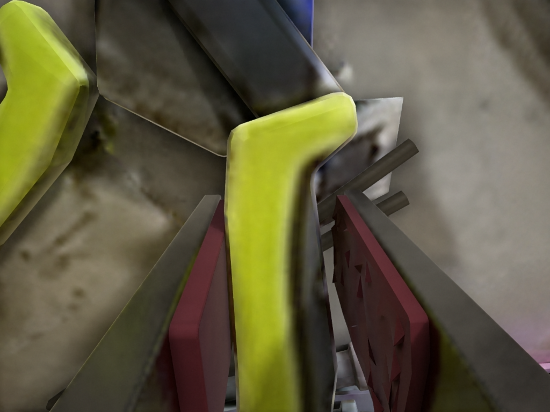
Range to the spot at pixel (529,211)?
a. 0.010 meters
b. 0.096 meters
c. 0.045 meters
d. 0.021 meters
b. 0.096 meters
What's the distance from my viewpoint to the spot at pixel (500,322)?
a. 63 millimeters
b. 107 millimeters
b. 107 millimeters
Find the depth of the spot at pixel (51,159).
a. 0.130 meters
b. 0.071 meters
b. 0.071 meters
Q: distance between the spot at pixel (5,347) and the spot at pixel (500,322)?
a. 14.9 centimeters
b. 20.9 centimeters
a. 14.9 centimeters
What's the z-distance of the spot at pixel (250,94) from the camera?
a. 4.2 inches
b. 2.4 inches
b. 2.4 inches
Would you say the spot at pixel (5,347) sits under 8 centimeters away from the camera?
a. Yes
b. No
b. No
